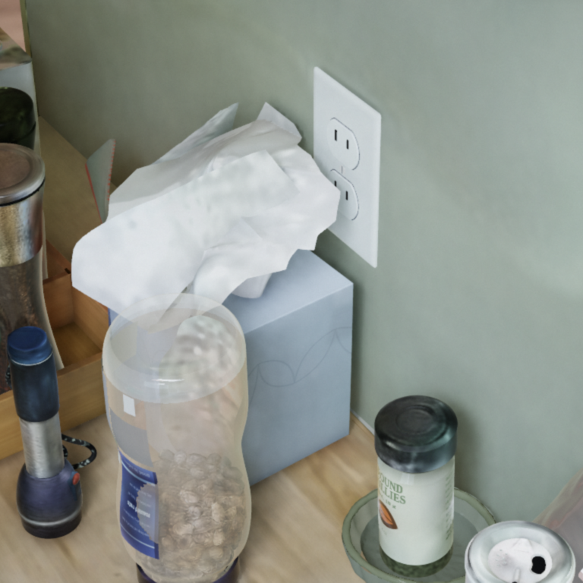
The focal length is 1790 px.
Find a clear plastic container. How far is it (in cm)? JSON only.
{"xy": [183, 414], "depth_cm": 99.0}
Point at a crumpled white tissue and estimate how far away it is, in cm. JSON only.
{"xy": [203, 244], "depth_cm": 108.1}
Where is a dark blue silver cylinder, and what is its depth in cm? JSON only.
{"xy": [59, 505], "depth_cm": 113.6}
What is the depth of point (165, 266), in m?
1.07
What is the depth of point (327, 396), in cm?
119.0
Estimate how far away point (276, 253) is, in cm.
108.6
